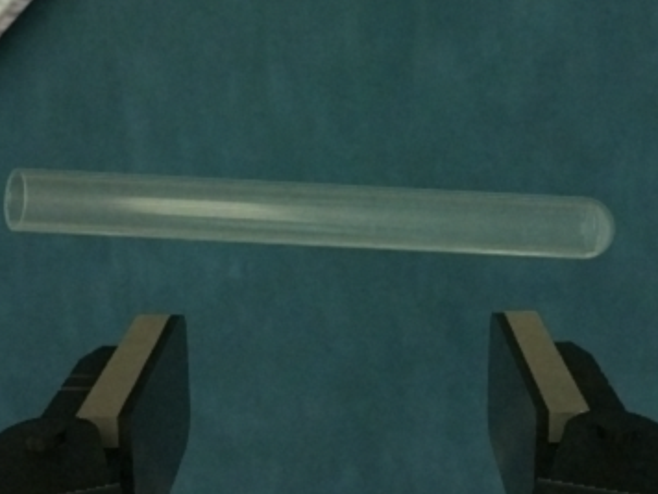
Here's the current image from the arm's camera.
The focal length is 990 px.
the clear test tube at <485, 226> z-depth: 320 mm.
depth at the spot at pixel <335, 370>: 360 mm.
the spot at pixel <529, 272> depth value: 347 mm.
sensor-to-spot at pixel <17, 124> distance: 336 mm.
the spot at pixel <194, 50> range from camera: 327 mm.
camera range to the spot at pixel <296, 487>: 374 mm.
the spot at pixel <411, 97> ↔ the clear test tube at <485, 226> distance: 51 mm.
